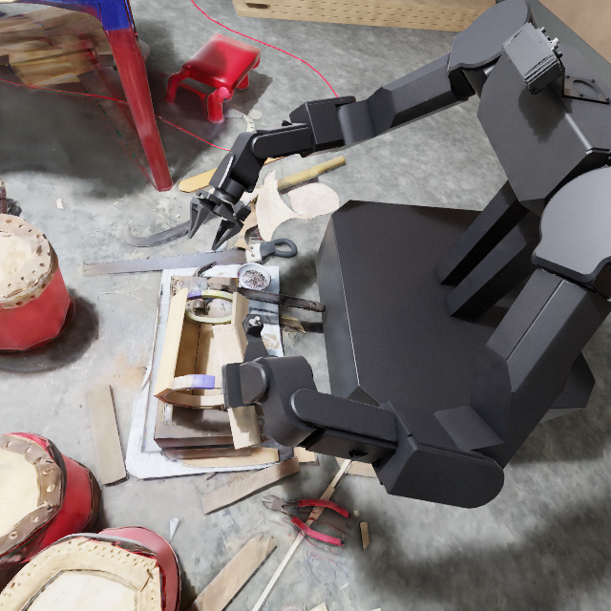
distance from camera to the red footstool at 207,67?

1397 mm

What's the depth to the wooden slat at 232,493?

852 mm

For the log: distance between the wooden slat at 232,493 and the red footstool at 207,67?

1423 mm

What's the range from the camera to the tan slat at 258,457?

899 mm

Is pixel 184,468 nearer the camera than pixel 415,236 is?

yes

Check whether the distance from the camera to pixel 166,462 exceeds 1700 mm.

no

Of pixel 413,432 and the hand saw at 114,268, which one is farther from the camera?

the hand saw at 114,268

